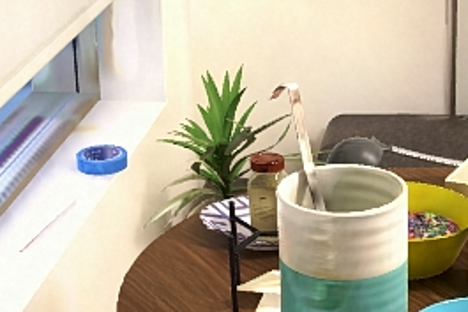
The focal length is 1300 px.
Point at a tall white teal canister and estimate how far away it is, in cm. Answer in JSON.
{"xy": [320, 309], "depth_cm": 128.2}
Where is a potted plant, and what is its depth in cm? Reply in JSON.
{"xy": [212, 117], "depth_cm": 269.3}
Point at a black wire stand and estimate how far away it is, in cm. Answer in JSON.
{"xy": [234, 217], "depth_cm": 149.3}
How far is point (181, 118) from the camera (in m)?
2.932
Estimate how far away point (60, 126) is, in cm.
262.9
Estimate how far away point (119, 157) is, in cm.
242.0
